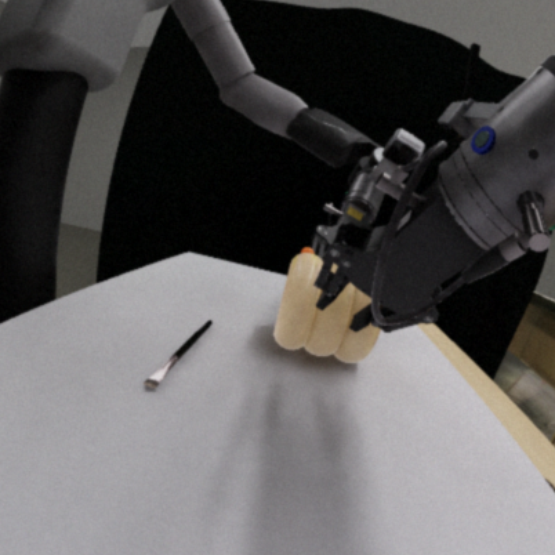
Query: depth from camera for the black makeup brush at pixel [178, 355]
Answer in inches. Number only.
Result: 10.3
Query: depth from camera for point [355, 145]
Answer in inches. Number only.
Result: 21.6
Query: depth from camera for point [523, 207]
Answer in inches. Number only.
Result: 3.8
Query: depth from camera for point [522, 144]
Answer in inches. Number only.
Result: 3.5
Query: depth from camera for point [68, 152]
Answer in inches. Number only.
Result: 13.4
